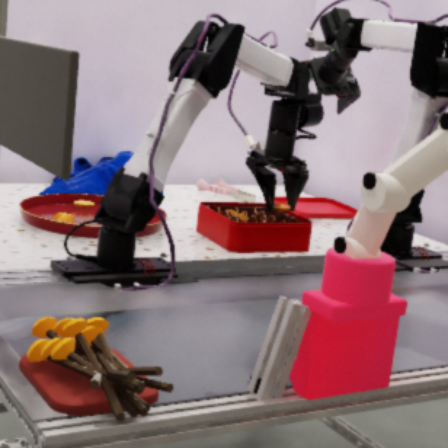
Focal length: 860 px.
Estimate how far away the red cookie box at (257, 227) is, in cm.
178.7
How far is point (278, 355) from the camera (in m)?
0.985
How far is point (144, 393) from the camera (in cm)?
94.1
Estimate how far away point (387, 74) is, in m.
2.193
